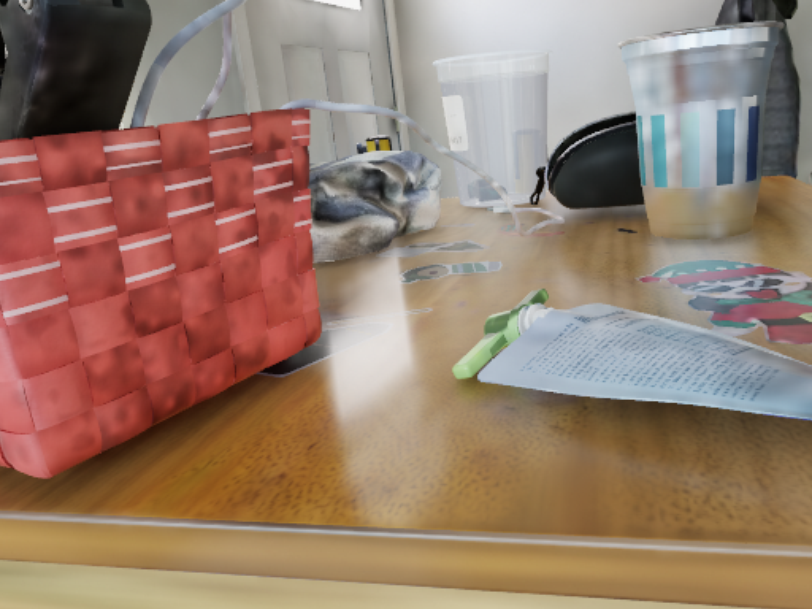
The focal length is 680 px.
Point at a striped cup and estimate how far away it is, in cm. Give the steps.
Position in the image: (708, 114)
Opposite edges: (699, 27), (725, 237)
Size in pixels = √((725 - 699)² + (237 - 27)²) = 212 px
Physical size ≈ 12.4 cm
Depth = focal length · physical size / size in pixels = 680 · 12.4 / 212 = 39.8 cm
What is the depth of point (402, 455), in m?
0.188
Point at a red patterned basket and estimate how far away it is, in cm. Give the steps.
Position in the image: (119, 292)
Opposite edges: (125, 128), (141, 432)
Size in pixels = √((141 - 125)² + (432 - 128)²) = 304 px
Physical size ≈ 8.8 cm
Depth = focal length · physical size / size in pixels = 680 · 8.8 / 304 = 19.7 cm
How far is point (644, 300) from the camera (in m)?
0.308
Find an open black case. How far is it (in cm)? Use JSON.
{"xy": [581, 170], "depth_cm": 52.7}
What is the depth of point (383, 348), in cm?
27.8
